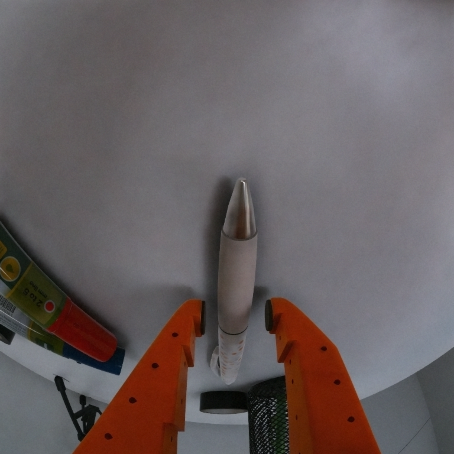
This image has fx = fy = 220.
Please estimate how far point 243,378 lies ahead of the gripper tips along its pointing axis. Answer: Around 1.4 centimeters forward.
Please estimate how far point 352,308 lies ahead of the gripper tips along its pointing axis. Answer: Around 0.7 centimeters forward.
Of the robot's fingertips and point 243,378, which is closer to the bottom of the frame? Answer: Point 243,378 is closer to the bottom edge than the robot's fingertips.
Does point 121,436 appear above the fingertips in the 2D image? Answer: No.
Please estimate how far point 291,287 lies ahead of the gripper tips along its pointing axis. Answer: Around 0.7 centimeters forward.
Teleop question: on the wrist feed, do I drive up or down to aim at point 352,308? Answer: Go down.
